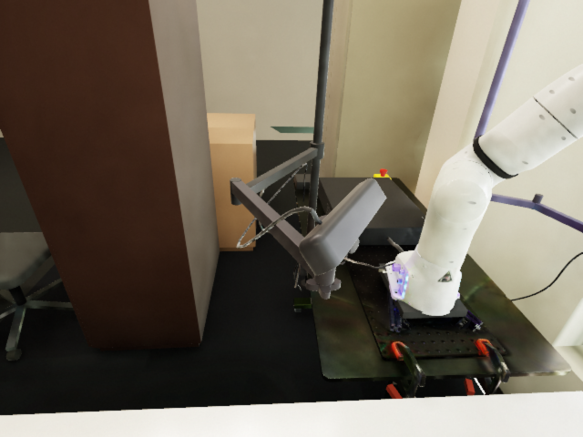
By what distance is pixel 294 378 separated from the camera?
163.2 centimetres

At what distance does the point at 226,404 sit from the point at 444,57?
2.099 m

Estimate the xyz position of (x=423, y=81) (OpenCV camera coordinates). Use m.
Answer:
(0.734, -0.764, 1.768)

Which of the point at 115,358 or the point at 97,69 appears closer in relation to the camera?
the point at 97,69

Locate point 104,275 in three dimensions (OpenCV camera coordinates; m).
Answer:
(-0.869, 0.264, 1.473)

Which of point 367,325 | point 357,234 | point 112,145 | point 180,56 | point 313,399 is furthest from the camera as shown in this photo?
point 313,399

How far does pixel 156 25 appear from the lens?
105.9cm

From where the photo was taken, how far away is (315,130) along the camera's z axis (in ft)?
2.847

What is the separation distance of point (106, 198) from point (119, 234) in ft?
0.575

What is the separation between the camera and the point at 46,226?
1.330m

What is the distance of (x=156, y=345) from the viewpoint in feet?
5.740

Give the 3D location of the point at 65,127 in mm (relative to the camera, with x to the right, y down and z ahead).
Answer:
(-820, -328, 1149)

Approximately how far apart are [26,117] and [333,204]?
3.797 ft

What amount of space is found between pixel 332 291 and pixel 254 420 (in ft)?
1.356

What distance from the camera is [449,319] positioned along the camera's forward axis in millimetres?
856

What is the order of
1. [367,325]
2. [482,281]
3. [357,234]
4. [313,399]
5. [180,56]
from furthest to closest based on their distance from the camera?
[313,399], [180,56], [482,281], [367,325], [357,234]

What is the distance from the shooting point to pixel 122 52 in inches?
41.36

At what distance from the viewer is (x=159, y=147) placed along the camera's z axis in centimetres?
121.2

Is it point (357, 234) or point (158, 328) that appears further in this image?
point (158, 328)

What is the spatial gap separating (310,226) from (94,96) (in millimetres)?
879

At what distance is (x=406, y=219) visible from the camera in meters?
1.185

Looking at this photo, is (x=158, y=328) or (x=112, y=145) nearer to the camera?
(x=112, y=145)

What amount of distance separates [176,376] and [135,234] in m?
0.780
